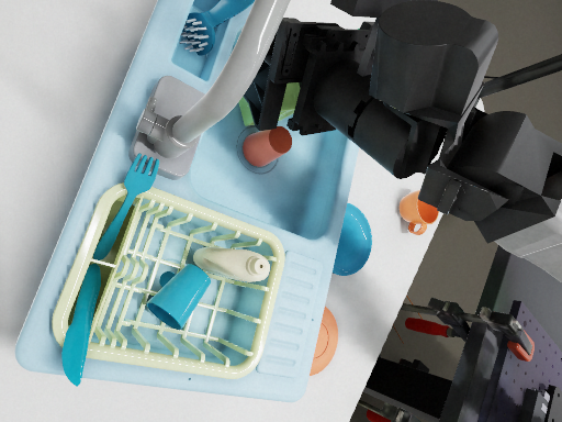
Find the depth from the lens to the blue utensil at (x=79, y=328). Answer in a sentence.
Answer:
Its depth is about 28.3 cm.
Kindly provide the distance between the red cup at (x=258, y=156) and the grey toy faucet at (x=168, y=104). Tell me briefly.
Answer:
roughly 13.3 cm
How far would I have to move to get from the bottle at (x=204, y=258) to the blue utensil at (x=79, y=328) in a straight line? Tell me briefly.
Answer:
About 11.9 cm.
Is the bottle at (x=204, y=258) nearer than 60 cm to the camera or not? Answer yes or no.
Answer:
yes
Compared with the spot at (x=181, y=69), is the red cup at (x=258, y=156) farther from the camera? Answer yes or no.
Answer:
yes
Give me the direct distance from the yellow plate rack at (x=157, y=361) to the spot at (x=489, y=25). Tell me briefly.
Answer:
roughly 33.6 cm
